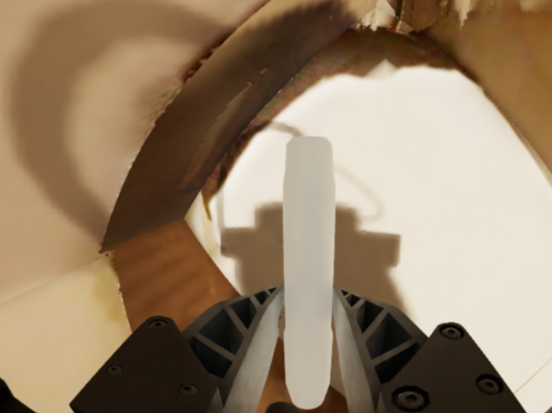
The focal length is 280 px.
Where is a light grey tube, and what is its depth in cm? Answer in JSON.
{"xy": [318, 242], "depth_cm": 9.3}
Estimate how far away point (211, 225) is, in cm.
24.4
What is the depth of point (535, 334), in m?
0.212
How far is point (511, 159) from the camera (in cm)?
19.4
